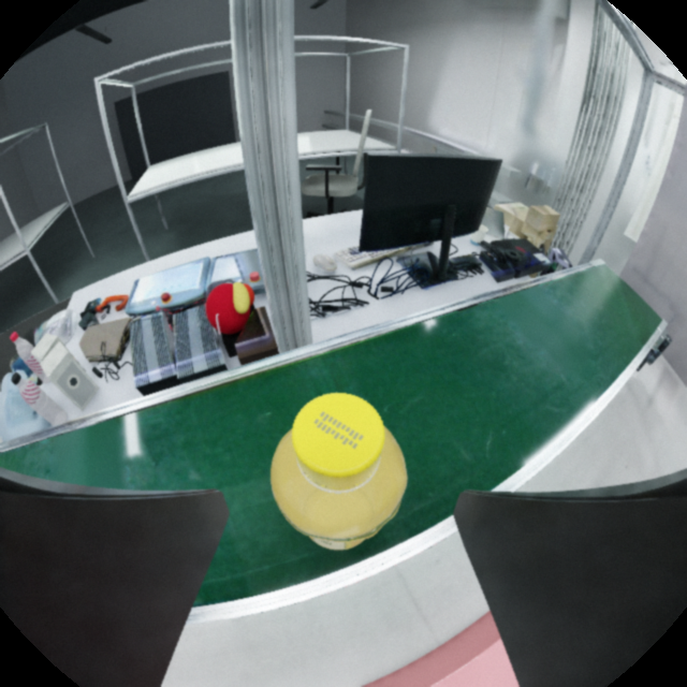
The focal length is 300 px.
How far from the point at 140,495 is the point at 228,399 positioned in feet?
1.063

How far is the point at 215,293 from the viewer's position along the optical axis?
2.199ft

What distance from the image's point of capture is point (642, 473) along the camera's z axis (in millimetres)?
416

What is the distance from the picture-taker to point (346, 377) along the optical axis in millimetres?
375

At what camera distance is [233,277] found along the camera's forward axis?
896mm

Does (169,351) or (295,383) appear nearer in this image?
(295,383)

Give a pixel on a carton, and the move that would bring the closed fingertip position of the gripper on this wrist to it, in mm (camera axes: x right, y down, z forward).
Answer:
(60, 361), offset (-730, -5, 442)

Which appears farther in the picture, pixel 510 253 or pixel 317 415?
pixel 510 253

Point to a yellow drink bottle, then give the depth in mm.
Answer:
[311, 507], 106 mm

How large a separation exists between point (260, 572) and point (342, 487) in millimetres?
224

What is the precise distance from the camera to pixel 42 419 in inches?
21.18

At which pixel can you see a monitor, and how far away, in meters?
(414, 199), 0.769 meters

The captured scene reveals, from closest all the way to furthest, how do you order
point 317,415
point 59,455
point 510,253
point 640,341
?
point 317,415
point 59,455
point 640,341
point 510,253

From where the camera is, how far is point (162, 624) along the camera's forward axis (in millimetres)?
36

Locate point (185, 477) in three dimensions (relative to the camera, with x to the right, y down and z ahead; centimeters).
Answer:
(-17.7, 15.0, 27.8)

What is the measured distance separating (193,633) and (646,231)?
5.285ft

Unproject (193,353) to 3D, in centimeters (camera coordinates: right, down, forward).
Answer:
(-37.3, 2.5, 67.9)

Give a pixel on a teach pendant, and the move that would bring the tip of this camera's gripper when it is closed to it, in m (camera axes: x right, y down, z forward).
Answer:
(179, 295), offset (-0.475, -0.189, 0.688)

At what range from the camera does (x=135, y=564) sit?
0.036 metres

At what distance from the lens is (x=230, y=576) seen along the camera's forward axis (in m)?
0.213

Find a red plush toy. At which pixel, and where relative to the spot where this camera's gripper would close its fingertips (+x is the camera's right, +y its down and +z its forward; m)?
(233, 318), offset (-0.255, -0.109, 0.580)

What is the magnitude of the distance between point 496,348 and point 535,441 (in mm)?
155
